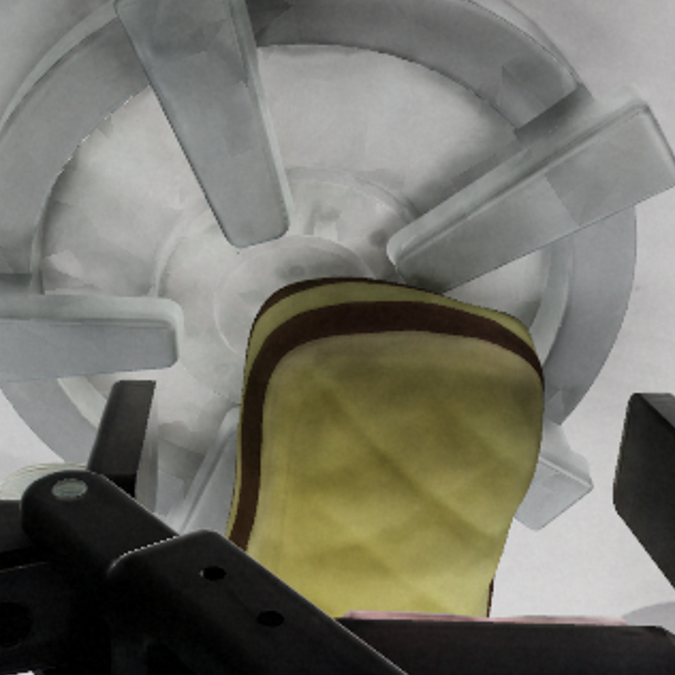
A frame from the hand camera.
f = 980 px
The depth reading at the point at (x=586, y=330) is 20 cm.
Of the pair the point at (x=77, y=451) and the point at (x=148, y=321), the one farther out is the point at (x=77, y=451).
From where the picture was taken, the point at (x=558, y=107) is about 17 cm away.
